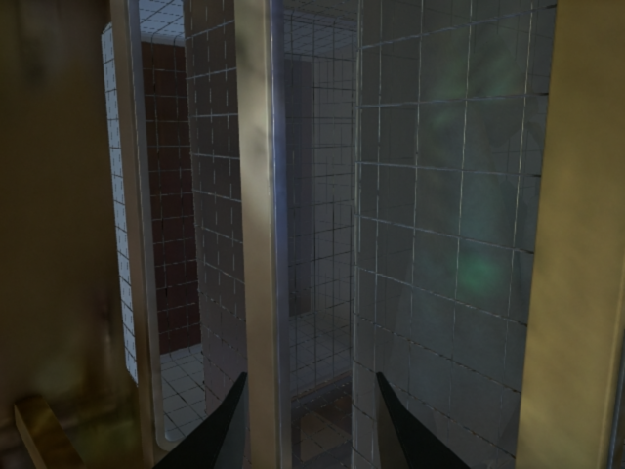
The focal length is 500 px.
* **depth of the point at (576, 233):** 7.5 inches
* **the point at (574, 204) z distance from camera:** 7.5 inches
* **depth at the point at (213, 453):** 6.3 inches
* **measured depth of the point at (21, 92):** 32.5 inches
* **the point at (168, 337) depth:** 30.2 inches
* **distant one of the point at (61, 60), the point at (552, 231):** the point at (61, 60)
